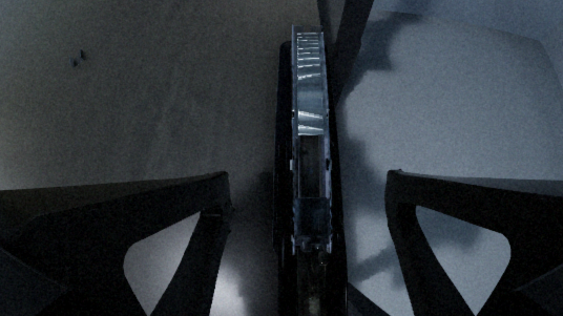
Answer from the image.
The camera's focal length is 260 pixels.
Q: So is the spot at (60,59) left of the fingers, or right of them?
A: The side of the gripper that the spot at (60,59) is on is the left.
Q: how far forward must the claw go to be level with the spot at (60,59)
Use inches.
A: The gripper's remaining advance to be level with the spot at (60,59) is 3.5 in.
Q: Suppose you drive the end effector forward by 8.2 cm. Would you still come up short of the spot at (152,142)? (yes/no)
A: no
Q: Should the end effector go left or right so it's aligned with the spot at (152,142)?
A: Relative to the end effector, the spot at (152,142) falls on the left.
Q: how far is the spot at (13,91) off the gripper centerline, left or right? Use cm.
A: To line the gripper up with the spot at (13,91), it needs to move 27.9 cm left.
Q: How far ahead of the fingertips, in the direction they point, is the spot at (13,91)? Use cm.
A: Only counting the approach direction, the spot at (13,91) is forward of the fingertip plane by 7.0 cm.
